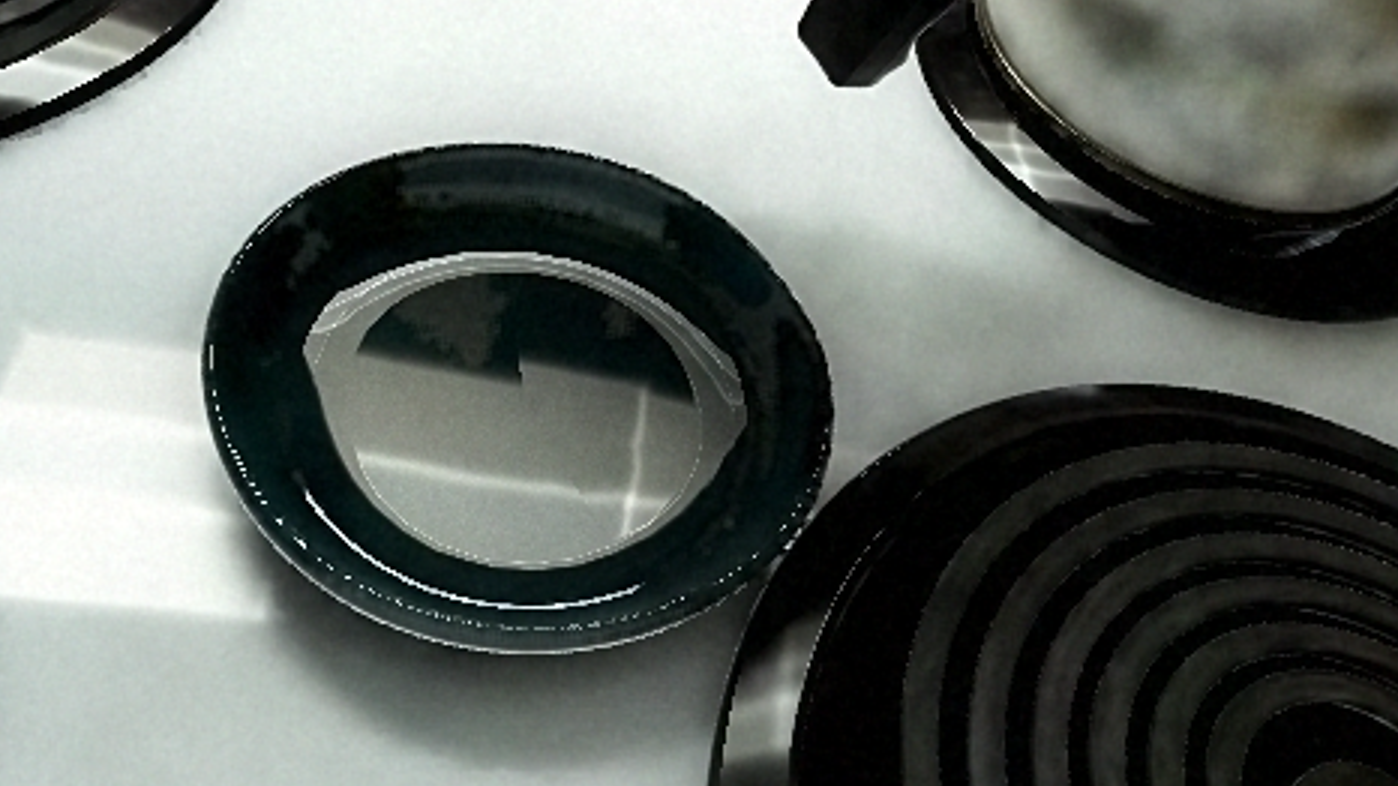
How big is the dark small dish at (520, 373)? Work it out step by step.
Physical span ~ 12.6 cm
Opposite edges: (204, 397), (833, 397)
Span in pixels = 833 - 204 = 629 px
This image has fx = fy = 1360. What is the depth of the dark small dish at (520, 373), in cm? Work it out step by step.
Distance from the camera = focal length * physical span / span in pixels = 1360 * 12.6 / 629 = 27.2 cm
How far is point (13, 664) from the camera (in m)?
0.240
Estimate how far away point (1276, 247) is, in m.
0.438
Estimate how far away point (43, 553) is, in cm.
25.4
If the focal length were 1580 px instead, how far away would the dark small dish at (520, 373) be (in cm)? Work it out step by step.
Distance from the camera = focal length * physical span / span in pixels = 1580 * 12.6 / 629 = 31.7 cm
